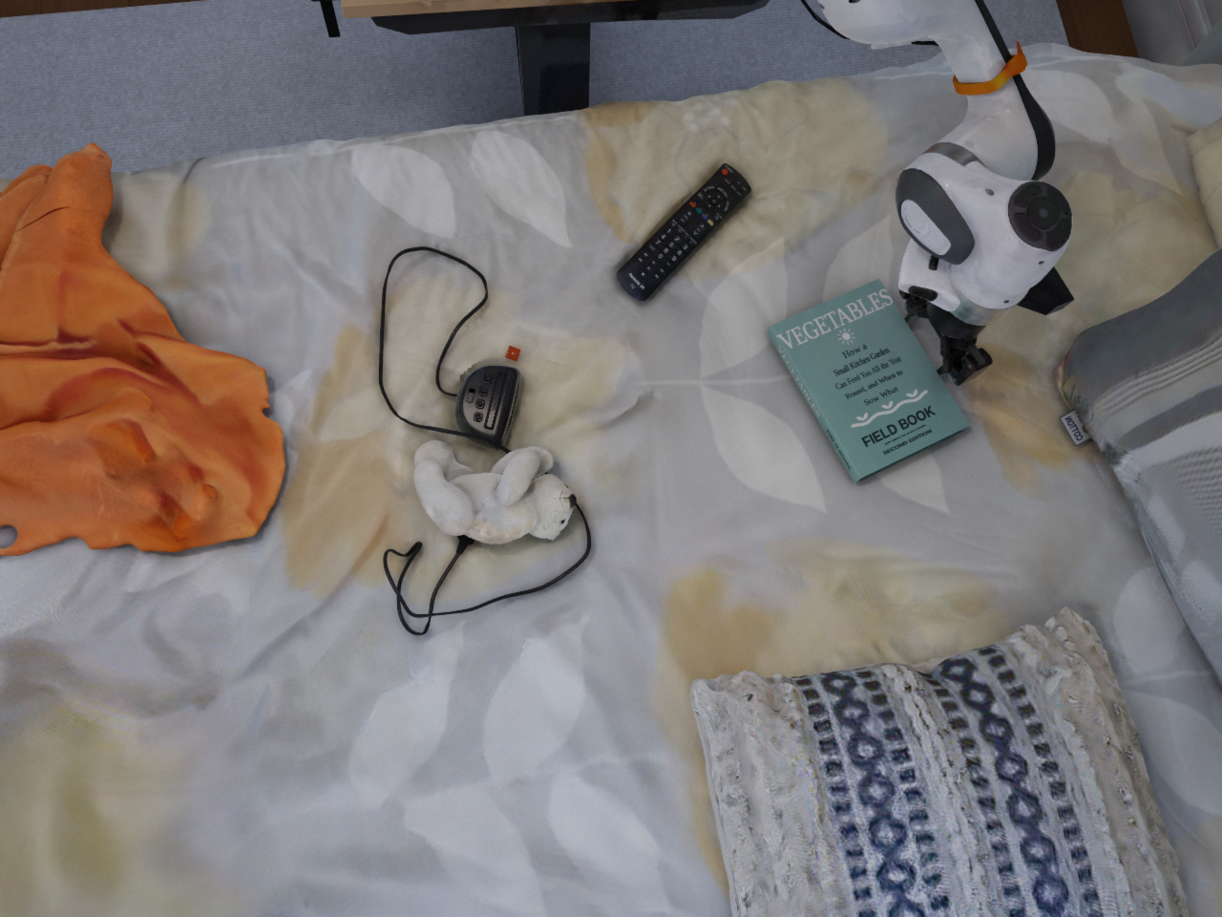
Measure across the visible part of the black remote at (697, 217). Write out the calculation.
Physical span ≈ 21.6 cm
Endpoints: (626, 291), (740, 174)
Span in pixels = √((740 - 626)² + (291 - 174)²) = 163 px
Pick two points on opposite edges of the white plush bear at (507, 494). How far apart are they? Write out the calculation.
Physical span ≈ 18.0 cm
Endpoints: (416, 489), (576, 499)
Span in pixels = √((576 - 416)² + (499 - 489)²) = 160 px
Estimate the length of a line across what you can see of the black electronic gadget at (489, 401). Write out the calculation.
Physical span ≈ 7.0 cm
Endpoints: (458, 394), (515, 408)
Span in pixels = √((515 - 458)² + (408 - 394)²) = 59 px
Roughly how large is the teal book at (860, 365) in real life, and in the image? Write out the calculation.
Physical span ≈ 21.8 cm
Endpoints: (823, 302), (913, 455)
Span in pixels = √((913 - 823)² + (455 - 302)²) = 178 px
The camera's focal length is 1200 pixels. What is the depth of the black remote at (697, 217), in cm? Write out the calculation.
Depth = focal length · physical span / span in pixels = 1200 · 21.6 / 163 = 159.0 cm
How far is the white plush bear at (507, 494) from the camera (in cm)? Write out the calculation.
Depth = focal length · physical span / span in pixels = 1200 · 18.0 / 160 = 135.0 cm
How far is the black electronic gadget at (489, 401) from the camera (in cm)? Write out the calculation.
Depth = focal length · physical span / span in pixels = 1200 · 7.0 / 59 = 142.4 cm
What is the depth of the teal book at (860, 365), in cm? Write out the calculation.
Depth = focal length · physical span / span in pixels = 1200 · 21.8 / 178 = 147.0 cm
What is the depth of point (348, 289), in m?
1.468
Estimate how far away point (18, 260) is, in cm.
138.6
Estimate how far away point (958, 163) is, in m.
1.209
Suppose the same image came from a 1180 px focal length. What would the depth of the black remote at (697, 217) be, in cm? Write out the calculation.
Depth = focal length · physical span / span in pixels = 1180 · 21.6 / 163 = 156.4 cm
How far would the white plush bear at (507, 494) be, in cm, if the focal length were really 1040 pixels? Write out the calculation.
Depth = focal length · physical span / span in pixels = 1040 · 18.0 / 160 = 117.0 cm
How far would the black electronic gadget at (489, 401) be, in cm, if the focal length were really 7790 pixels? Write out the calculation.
Depth = focal length · physical span / span in pixels = 7790 · 7.0 / 59 = 924.2 cm
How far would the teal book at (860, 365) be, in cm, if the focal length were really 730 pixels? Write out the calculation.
Depth = focal length · physical span / span in pixels = 730 · 21.8 / 178 = 89.4 cm
